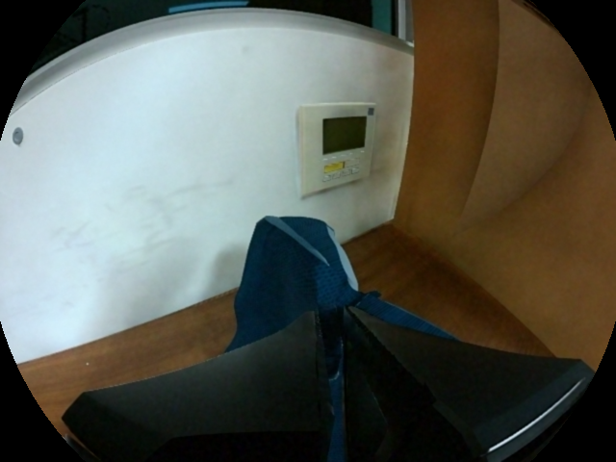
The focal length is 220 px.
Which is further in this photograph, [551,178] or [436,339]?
[551,178]

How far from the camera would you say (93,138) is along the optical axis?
0.432 ft

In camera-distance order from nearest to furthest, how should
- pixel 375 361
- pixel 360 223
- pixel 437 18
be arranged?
1. pixel 375 361
2. pixel 437 18
3. pixel 360 223

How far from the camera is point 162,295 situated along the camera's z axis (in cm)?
27.3

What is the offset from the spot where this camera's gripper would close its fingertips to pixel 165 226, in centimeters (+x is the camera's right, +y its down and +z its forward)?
(-18.1, -4.2, 14.8)

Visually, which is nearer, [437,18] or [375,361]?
[375,361]

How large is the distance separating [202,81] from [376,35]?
25.6 cm

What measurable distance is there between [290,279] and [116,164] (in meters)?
0.216

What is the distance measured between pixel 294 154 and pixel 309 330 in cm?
26.2

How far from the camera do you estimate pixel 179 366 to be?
22.9 centimetres

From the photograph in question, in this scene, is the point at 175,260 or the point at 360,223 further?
the point at 360,223

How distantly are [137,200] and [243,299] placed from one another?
0.168 metres

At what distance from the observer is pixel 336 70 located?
23.5 centimetres

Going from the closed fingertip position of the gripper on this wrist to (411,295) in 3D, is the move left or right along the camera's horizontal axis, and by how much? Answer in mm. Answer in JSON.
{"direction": "right", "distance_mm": 163}

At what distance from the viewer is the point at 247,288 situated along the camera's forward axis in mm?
160

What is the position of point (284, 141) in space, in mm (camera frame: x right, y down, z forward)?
(-29, -111, 259)

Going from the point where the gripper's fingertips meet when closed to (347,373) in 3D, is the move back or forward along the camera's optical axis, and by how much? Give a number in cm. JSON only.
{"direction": "back", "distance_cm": 2.1}

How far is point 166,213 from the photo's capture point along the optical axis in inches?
8.79

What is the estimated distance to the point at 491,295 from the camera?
303 mm

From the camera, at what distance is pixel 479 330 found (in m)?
0.254

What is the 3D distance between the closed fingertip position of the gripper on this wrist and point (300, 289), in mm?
27

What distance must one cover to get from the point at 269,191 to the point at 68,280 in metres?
0.323

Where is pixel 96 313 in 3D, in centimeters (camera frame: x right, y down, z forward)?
(-32.7, 12.7, 21.3)

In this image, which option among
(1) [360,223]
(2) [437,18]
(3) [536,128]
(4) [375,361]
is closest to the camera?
(4) [375,361]

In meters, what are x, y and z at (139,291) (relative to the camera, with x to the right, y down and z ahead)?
(-0.244, 0.087, 0.246)

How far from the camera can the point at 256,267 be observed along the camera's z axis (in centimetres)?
15.4

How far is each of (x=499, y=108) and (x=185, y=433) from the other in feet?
1.268
